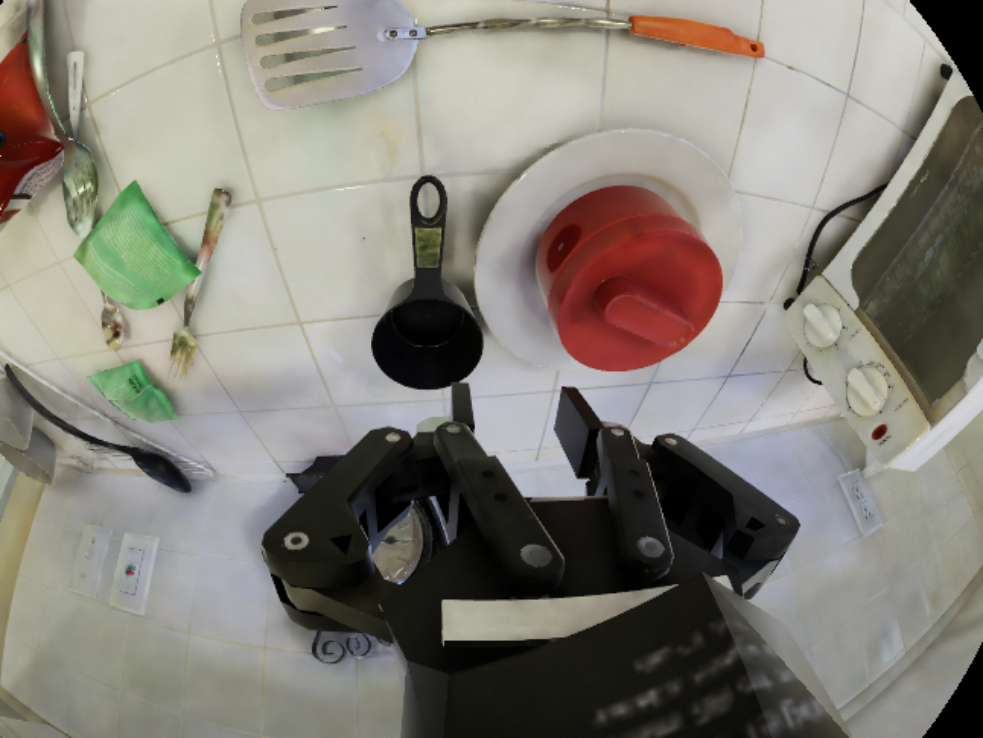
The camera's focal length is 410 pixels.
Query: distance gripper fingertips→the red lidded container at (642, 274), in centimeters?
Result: The fingertips are 12.1 centimeters from the red lidded container at (642, 274).
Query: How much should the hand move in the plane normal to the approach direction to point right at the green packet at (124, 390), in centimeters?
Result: To center the green packet at (124, 390) on the tool axis, the gripper moves 36.9 centimeters to the left and 6.1 centimeters down.
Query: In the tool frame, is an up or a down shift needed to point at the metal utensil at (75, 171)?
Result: In the end effector's frame, pointing straight at the metal utensil at (75, 171) requires the gripper to move up.
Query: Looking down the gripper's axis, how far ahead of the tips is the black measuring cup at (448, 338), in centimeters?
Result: Something like 16.9 centimeters.
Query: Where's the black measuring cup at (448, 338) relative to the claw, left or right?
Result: left
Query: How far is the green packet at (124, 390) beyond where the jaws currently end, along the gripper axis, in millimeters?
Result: About 151 millimeters, forward only.
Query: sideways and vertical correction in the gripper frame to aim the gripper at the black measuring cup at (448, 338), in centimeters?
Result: The sideways and vertical offset from the gripper's axis to the black measuring cup at (448, 338) is 2.7 centimeters to the left and 2.4 centimeters down.
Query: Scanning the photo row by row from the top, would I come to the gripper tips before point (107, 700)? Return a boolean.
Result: True.
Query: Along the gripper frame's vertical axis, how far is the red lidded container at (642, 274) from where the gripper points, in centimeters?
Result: The up/down move of the end effector in its own frame that lines it up with the red lidded container at (642, 274) is 4.9 centimeters up.
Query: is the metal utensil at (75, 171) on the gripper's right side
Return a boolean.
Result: False
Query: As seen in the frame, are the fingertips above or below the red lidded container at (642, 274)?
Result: The fingertips appear below the red lidded container at (642, 274) in the frame.
